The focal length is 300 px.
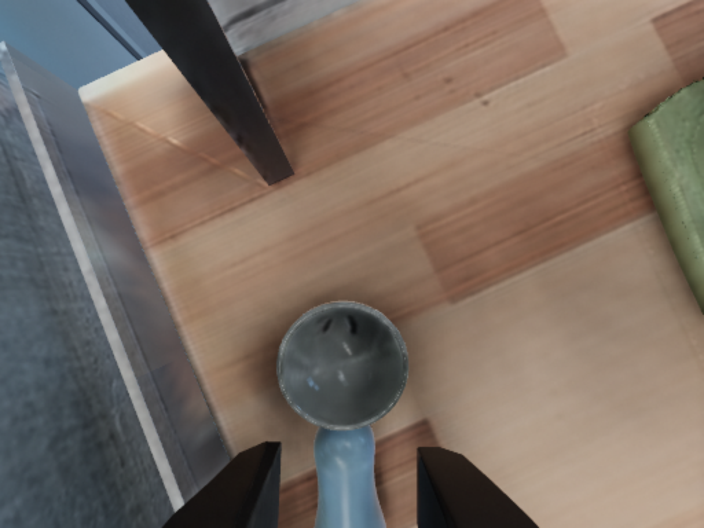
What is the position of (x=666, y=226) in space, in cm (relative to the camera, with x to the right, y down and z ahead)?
(10.2, -1.2, 9.8)

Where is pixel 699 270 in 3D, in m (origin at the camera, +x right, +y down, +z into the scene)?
(0.108, 0.002, 0.094)

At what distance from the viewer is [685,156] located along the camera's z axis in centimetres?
9.3

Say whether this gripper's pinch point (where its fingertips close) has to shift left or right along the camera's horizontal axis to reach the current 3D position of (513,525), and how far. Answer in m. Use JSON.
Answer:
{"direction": "right", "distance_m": 0.030}

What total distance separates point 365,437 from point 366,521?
0.069ft

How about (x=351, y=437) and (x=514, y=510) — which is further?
(x=351, y=437)

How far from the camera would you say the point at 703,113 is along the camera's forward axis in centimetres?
9.3

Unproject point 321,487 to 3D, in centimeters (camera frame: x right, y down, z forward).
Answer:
(-0.9, 6.2, 8.4)

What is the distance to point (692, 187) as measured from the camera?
0.093 metres

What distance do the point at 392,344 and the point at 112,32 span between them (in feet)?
1.172

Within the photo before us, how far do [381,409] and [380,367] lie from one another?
1.3 centimetres

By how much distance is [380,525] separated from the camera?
86 millimetres

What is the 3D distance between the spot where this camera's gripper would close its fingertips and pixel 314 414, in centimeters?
2.2

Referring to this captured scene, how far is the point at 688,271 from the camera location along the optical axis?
0.318 ft

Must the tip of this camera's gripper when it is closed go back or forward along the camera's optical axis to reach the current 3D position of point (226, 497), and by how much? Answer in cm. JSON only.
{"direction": "back", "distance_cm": 2.0}

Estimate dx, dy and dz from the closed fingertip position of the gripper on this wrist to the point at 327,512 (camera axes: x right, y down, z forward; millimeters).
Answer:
(-6, 6, 0)

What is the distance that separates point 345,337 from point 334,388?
0.053 ft

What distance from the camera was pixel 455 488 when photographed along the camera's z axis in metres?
0.065

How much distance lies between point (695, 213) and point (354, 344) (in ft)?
0.370

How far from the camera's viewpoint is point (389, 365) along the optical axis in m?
0.093

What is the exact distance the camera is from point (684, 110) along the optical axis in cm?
9.3

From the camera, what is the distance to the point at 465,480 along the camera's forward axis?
0.222ft

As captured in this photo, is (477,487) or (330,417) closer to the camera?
(477,487)

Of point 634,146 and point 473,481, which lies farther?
point 634,146
